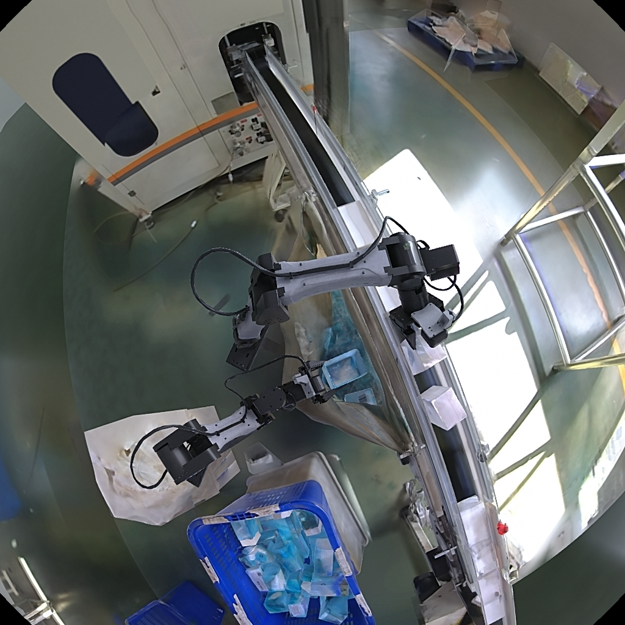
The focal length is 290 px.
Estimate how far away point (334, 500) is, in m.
1.251
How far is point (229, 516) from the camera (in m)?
0.734
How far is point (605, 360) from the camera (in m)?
0.936
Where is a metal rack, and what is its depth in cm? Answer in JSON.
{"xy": [581, 167], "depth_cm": 75.9}
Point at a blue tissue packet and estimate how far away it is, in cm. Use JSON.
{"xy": [337, 375], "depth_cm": 77.5}
